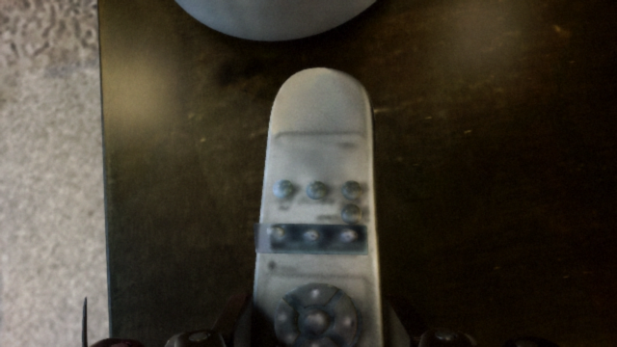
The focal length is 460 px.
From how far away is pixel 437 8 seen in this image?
248mm

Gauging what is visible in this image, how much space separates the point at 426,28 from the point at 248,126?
11.0cm

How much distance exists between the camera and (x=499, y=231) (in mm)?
221

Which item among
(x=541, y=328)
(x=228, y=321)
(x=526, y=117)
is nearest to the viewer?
(x=228, y=321)

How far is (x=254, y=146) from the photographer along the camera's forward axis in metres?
0.246

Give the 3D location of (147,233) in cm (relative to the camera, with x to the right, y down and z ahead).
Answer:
(-8.6, 3.2, 24.4)

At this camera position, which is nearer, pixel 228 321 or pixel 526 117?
pixel 228 321

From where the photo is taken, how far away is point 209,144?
0.819ft

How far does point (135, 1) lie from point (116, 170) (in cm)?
10.3

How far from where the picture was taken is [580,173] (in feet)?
0.727

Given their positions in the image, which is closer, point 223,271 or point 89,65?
point 223,271

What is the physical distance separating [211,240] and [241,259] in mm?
19

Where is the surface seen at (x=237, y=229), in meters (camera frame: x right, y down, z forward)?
(-0.037, 0.029, 0.238)

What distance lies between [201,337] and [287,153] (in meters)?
0.072

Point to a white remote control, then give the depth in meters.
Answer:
(332,170), 0.163 meters

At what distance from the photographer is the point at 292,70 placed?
252 millimetres

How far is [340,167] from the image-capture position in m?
0.163

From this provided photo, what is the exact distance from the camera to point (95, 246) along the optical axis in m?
0.656
